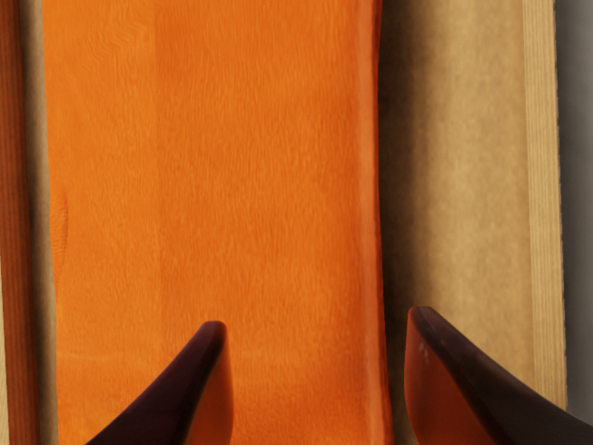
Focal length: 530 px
Input: The wooden tray wall at (4,113) — depth? Tell me briefly.
Output: The depth is 273 millimetres.
Input: does the camera sit more than 100 millimetres from point (210,112)
Return a boolean.
Output: true
Input: distance camera point (443,44)
Tell me briefly.
Output: Point (443,44) sits about 181 millimetres away.
Input: What distance separates point (15,248) from the camera? Tell me briefly.
Output: About 277 millimetres from the camera.
Input: Tell me the distance between point (73,52) and the wooden tray wall at (4,113). Tell me briefly.
Output: Somewhere around 64 millimetres.
